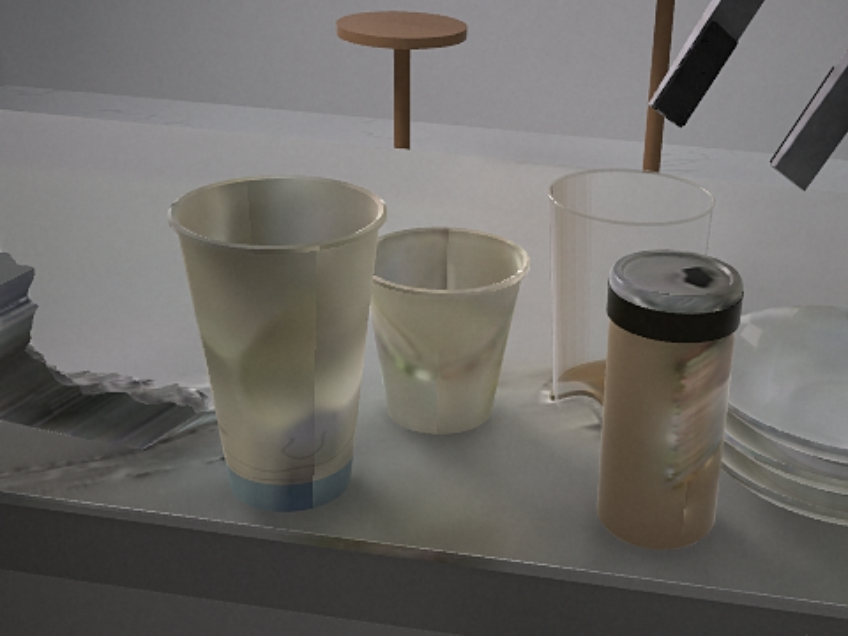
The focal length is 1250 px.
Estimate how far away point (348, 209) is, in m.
0.576
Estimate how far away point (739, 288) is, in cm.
52.2
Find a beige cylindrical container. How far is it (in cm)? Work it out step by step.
Location: (661, 421)
Edge pixels: (602, 431), (722, 443)
Size in the image = sqrt((722 - 602)^2 + (443 - 431)^2) = 121 px
Physical size ≈ 5.3 cm
Distance = focal length * physical size / size in the image = 1250 * 5.3 / 121 = 54.8 cm
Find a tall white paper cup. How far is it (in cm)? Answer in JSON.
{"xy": [317, 244], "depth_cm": 50.6}
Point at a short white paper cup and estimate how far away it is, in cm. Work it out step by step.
Location: (447, 278)
Edge pixels: (432, 432), (456, 228)
Size in the image = sqrt((456 - 432)^2 + (432 - 228)^2) = 205 px
Physical size ≈ 11.1 cm
Distance = focal length * physical size / size in the image = 1250 * 11.1 / 205 = 67.7 cm
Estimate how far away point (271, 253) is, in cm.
50.1
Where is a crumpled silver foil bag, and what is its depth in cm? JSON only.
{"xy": [94, 412], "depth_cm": 59.3}
